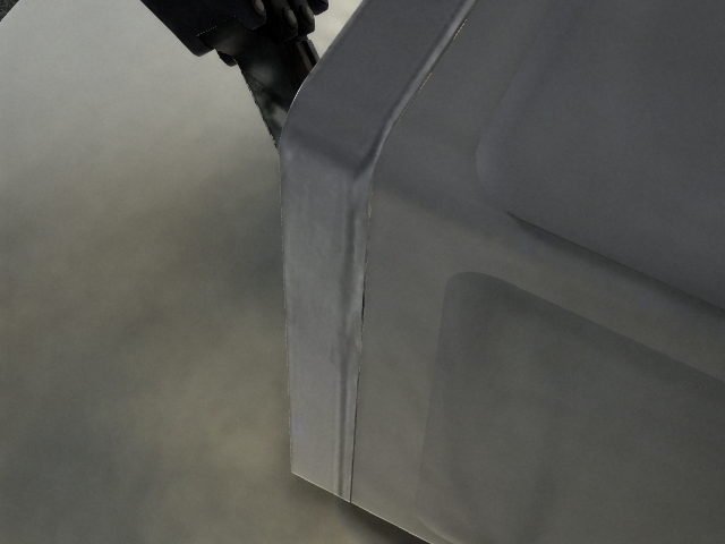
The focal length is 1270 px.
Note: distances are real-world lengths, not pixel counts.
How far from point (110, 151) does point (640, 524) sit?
34.0 cm

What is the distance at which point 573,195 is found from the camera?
1.004 feet

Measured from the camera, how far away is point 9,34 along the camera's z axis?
66.0cm

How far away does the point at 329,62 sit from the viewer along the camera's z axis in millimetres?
328

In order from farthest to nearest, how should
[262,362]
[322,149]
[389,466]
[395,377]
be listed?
[262,362]
[389,466]
[395,377]
[322,149]

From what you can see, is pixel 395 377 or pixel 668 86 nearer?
pixel 668 86

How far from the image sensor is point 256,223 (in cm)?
60.3

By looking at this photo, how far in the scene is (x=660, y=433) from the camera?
0.344 m

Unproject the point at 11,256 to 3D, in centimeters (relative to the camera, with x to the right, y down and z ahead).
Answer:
(-16.2, -0.7, 58.9)

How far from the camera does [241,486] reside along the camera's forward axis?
53.4cm

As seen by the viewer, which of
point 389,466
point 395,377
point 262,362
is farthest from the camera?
point 262,362

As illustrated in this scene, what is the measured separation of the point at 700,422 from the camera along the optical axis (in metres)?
0.330

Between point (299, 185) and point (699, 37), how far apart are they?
0.367 ft

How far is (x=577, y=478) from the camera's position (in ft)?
1.279

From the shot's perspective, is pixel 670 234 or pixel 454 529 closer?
pixel 670 234

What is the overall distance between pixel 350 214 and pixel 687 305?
0.297ft

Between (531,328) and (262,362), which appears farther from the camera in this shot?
(262,362)

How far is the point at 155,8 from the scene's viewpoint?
38.0 cm

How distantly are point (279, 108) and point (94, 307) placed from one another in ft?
0.678

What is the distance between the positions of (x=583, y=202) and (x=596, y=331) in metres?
0.037

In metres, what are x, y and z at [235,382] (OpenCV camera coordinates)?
(-0.056, 0.048, 0.559)

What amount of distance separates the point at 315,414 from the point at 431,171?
16.1 centimetres

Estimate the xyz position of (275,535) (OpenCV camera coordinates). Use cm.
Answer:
(-3.6, 10.8, 52.3)
